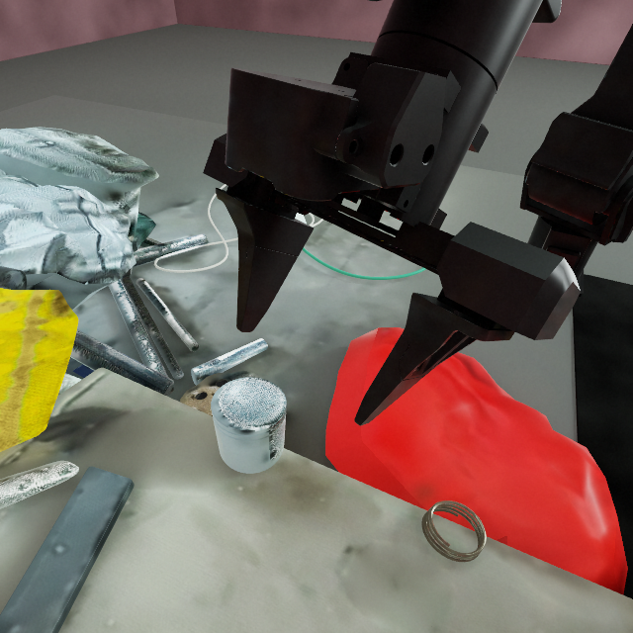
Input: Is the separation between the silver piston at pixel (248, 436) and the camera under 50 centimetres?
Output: yes
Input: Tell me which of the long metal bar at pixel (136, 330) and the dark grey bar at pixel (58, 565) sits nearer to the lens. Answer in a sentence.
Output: Between the dark grey bar at pixel (58, 565) and the long metal bar at pixel (136, 330), the nearer to the camera turns out to be the dark grey bar.
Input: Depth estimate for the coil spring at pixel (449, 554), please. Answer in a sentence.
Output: Looking through the camera, the coil spring at pixel (449, 554) is about 31.3 centimetres away.
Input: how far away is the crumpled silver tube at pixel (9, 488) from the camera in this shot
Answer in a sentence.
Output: The estimated depth of the crumpled silver tube at pixel (9, 488) from the camera is 32.9 centimetres.
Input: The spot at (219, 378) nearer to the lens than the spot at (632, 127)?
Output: no
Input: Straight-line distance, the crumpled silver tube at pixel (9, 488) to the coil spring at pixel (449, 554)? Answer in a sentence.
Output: A string stretched from the crumpled silver tube at pixel (9, 488) to the coil spring at pixel (449, 554) would measure 34.5 centimetres.
